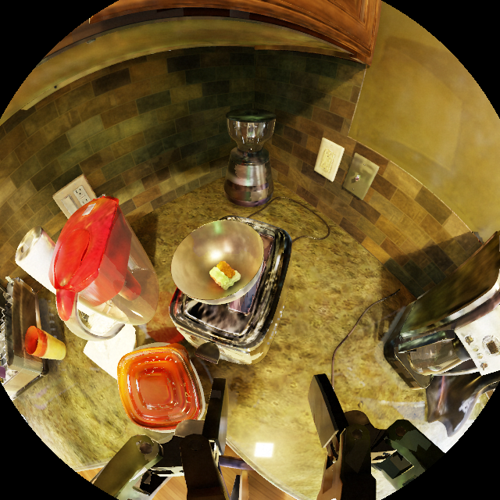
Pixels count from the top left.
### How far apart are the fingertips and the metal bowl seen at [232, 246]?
Around 22.2 cm

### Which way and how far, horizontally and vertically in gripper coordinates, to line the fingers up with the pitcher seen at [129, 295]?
Left 22.7 cm; down 4.5 cm

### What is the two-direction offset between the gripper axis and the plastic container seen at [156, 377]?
Left 17.3 cm; down 17.5 cm

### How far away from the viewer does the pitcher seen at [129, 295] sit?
Around 29.6 cm

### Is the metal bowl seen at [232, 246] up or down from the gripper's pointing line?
Up

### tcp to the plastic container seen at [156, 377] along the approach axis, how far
Around 14.1 cm

